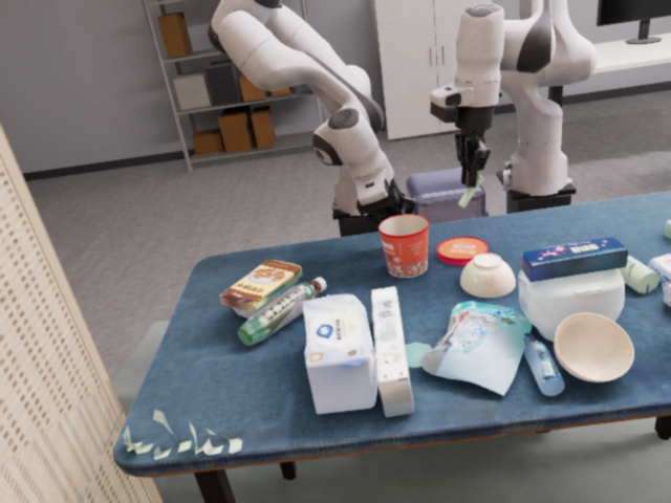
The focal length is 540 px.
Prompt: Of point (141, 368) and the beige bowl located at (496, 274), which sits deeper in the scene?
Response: point (141, 368)

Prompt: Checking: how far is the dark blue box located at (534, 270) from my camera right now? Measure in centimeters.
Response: 89.9cm

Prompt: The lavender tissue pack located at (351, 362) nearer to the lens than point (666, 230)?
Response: yes

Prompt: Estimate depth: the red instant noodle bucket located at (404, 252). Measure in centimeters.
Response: 117.0cm

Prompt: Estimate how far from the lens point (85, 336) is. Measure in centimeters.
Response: 104.9cm

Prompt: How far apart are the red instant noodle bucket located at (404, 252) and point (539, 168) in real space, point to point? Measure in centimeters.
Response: 54.0cm

